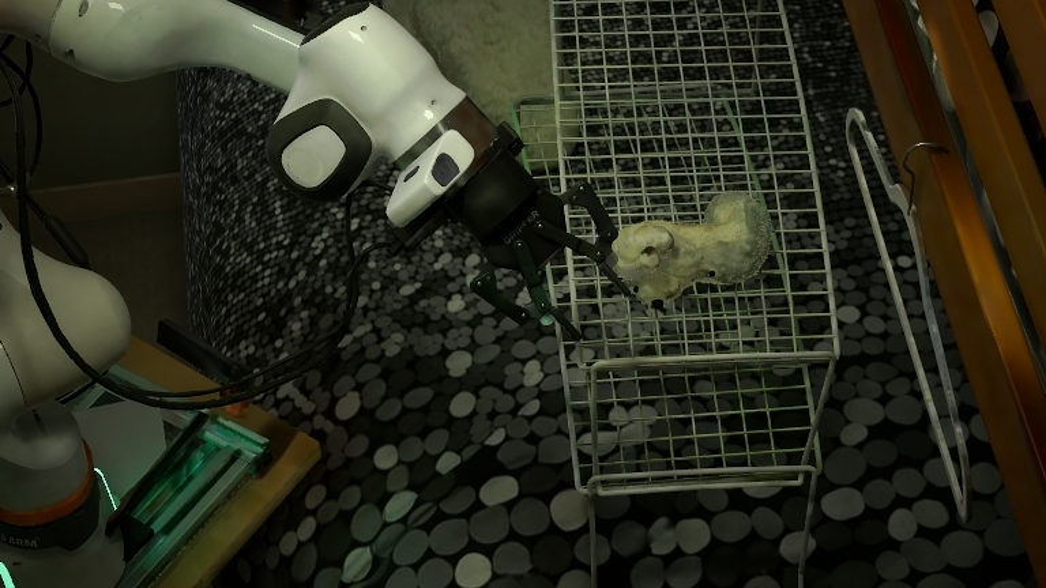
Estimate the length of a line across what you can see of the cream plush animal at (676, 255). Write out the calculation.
Real size ≈ 16.0 cm
Endpoints: (619, 275), (770, 224)
Size in pixels = √((770 - 619)² + (275 - 224)²) = 159 px
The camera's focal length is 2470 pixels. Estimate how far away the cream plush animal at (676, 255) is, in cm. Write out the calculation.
Distance = focal length × real size / size in pixels = 2470 × 16.0 / 159 = 248.6 cm
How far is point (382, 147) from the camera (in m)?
2.147
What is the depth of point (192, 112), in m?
3.271
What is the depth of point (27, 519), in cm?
242.7
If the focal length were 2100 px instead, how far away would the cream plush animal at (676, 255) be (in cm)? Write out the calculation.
Distance = focal length × real size / size in pixels = 2100 × 16.0 / 159 = 211.3 cm
